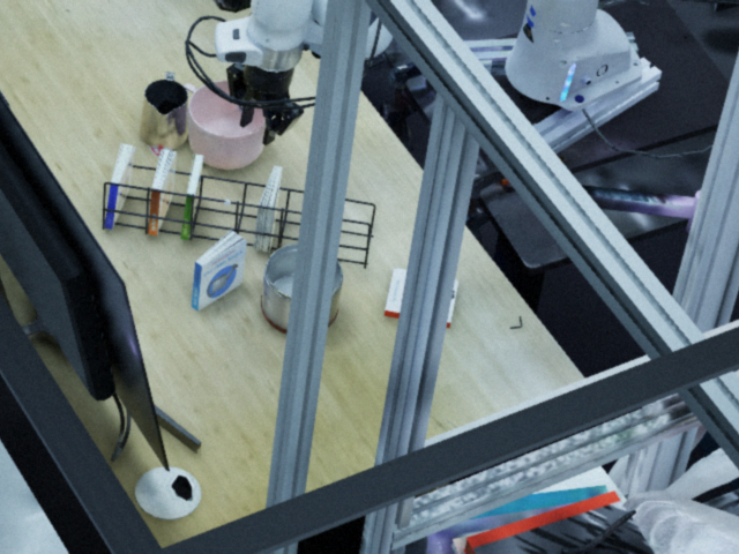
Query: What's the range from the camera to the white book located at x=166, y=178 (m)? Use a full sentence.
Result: The white book located at x=166, y=178 sits 4.41 m from the camera.
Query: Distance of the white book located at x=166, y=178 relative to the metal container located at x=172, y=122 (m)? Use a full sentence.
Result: As the crow flies, the metal container located at x=172, y=122 to the white book located at x=166, y=178 is 0.16 m.
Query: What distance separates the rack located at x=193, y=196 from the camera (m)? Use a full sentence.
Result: The range from the camera to the rack located at x=193, y=196 is 4.37 m.
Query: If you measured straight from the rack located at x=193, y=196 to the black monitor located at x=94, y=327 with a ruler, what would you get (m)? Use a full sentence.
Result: The straight-line distance between the rack located at x=193, y=196 and the black monitor located at x=94, y=327 is 0.47 m.
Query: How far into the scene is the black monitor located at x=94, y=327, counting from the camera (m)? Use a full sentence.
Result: Relative to the camera, the black monitor located at x=94, y=327 sits at a depth of 3.95 m.
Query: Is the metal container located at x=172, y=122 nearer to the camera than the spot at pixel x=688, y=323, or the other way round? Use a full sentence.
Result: Comparing the spot at pixel x=688, y=323 and the metal container located at x=172, y=122, the smaller distance from the camera belongs to the spot at pixel x=688, y=323.
